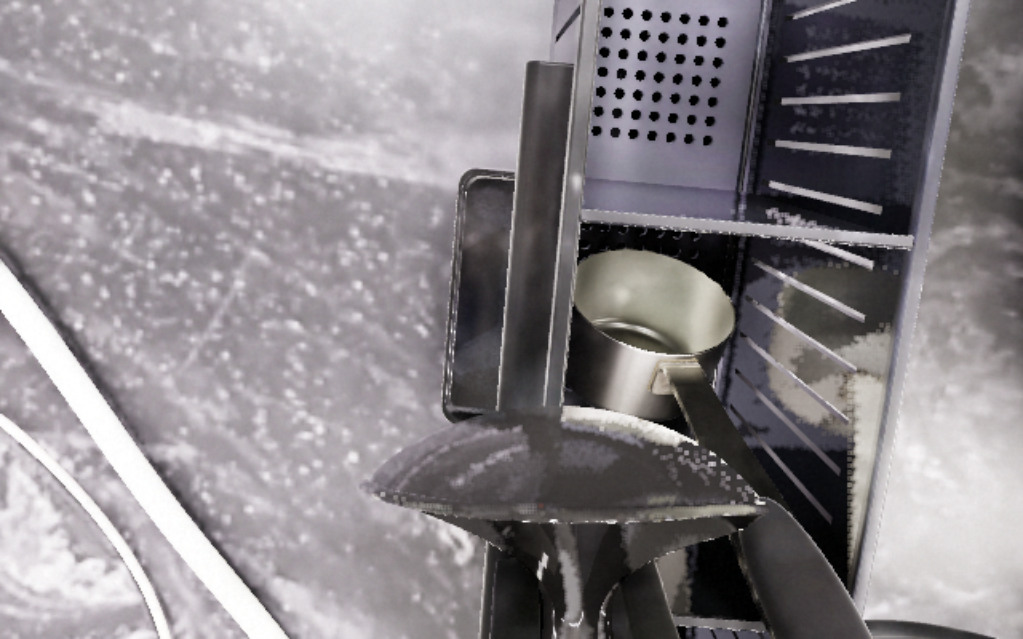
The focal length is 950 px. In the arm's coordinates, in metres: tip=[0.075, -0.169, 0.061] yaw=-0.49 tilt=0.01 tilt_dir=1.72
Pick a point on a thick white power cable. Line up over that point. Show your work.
Thick white power cable: at (80, 396)
Going straight down, the gripper lands at: (552, 425)
Gap right in the image: about -0.134 m
Gap up in the image: about 0.008 m
Image right, in the arm's axes = (cos(yaw), sin(yaw)) = (cos(-0.49), sin(-0.49)) = (0.882, -0.471)
Image up, in the arm's axes = (-sin(yaw), cos(yaw)) = (0.471, 0.882)
Move = gap right * image right + gap up * image up = -0.134 * (0.882, -0.471) + 0.008 * (0.471, 0.882) = (-0.114, 0.070) m
New position = tip + move = (0.075, -0.169) + (-0.114, 0.070) = (-0.039, -0.099) m
Length of the move = sqrt((-0.114)^2 + 0.070^2) = 0.134 m
Lined up already (within 0.02 m)? 0.134 >= 0.02, so no
